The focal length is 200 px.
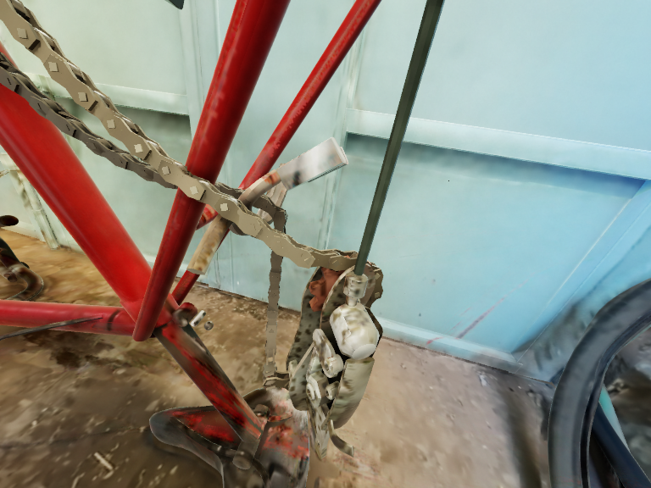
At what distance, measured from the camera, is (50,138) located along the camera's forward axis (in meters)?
0.127

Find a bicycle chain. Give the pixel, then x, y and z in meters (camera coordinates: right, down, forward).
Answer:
(13,12), at (-0.106, -0.079, 0.068)

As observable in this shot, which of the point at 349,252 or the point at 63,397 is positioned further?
the point at 63,397

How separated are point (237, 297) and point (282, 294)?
143 mm

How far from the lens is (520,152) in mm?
319

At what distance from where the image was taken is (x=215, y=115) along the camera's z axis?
0.233ft

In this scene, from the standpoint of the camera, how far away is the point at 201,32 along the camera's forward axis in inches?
13.71

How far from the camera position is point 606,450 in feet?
0.993

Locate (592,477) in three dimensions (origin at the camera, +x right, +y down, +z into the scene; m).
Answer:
(0.389, 0.341, 0.293)

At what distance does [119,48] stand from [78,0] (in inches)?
3.84

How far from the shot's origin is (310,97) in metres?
0.133

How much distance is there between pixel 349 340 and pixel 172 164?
3.71 inches

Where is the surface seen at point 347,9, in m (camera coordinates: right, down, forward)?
(0.033, -0.344, 0.295)

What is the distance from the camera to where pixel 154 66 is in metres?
0.420

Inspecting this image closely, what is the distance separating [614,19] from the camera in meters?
0.268

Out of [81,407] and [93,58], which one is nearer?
[81,407]

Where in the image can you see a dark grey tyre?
[595, 347]

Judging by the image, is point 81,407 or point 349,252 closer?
point 349,252

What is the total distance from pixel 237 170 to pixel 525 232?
1.927 feet
